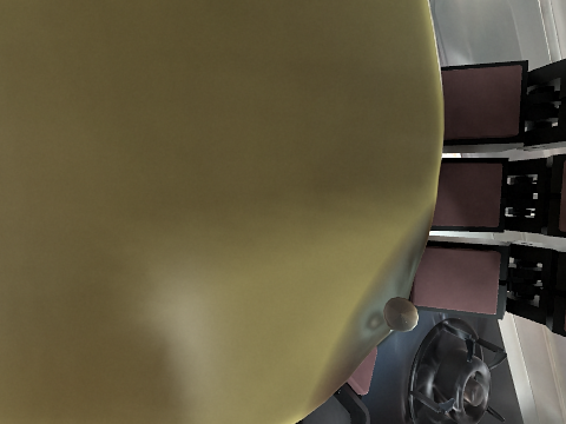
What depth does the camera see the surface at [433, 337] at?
approximately 403 mm
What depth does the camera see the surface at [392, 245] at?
approximately 81 mm
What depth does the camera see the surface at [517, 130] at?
approximately 80 mm
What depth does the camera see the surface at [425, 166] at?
approximately 77 mm
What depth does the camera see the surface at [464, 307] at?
approximately 88 mm
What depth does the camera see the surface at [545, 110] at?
approximately 84 mm
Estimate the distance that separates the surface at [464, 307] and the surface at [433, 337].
approximately 409 mm
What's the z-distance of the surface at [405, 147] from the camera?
approximately 69 mm
